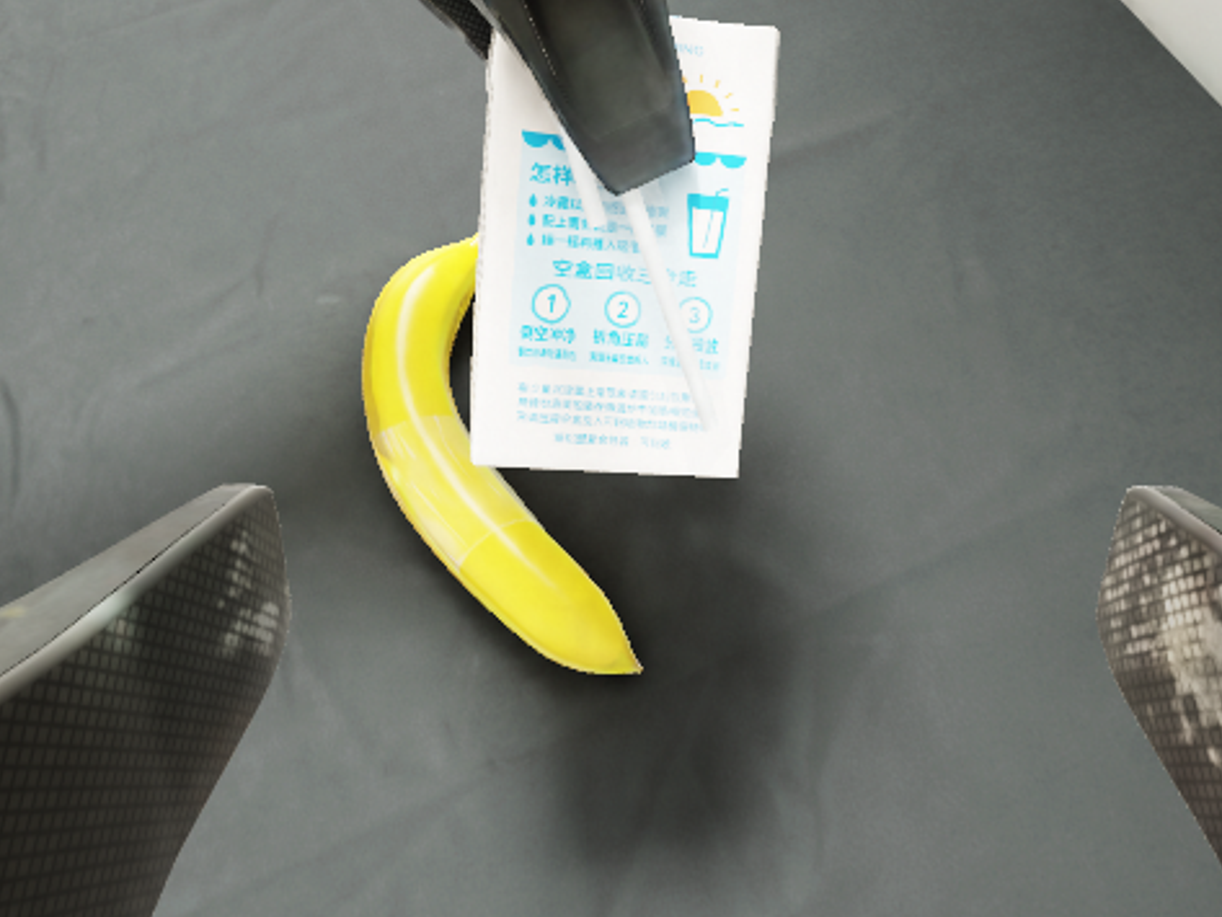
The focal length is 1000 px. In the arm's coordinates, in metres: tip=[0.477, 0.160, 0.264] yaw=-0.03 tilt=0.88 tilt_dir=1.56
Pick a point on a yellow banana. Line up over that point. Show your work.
Yellow banana: at (499, 551)
Spot straight below the gripper: (679, 764)
Offset right in the image ≈ -0.061 m
Offset up in the image ≈ 0.063 m
Image right, in the arm's axes = (cos(yaw), sin(yaw)) = (cos(-0.03), sin(-0.03)) = (1.000, -0.030)
Image up, in the arm's axes = (-sin(yaw), cos(yaw)) = (0.030, 1.000)
Move = offset right · image right + offset up · image up = -0.061 · (1.000, -0.030) + 0.063 · (0.030, 1.000) = (-0.059, 0.065) m
Target = tip + move = (0.477, 0.160) + (-0.059, 0.065) = (0.418, 0.225) m
Distance to move = √((-0.059)² + 0.065²) = 0.088 m
Lined up to begin with (within 0.02 m)? 0.088 ≥ 0.02, so no
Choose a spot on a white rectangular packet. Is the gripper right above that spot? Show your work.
White rectangular packet: at (590, 319)
Spot straight below the gripper: (679, 764)
Offset right in the image ≈ -0.021 m
Offset up in the image ≈ 0.077 m
Image right, in the arm's axes = (cos(yaw), sin(yaw)) = (cos(-0.03), sin(-0.03)) = (1.000, -0.030)
Image up, in the arm's axes = (-sin(yaw), cos(yaw)) = (0.030, 1.000)
Move = offset right · image right + offset up · image up = -0.021 · (1.000, -0.030) + 0.077 · (0.030, 1.000) = (-0.019, 0.078) m
Target = tip + move = (0.477, 0.160) + (-0.019, 0.078) = (0.458, 0.238) m
Distance to move = √((-0.019)² + 0.078²) = 0.080 m
Lined up (within 0.02 m)? 0.080 ≥ 0.02, so no
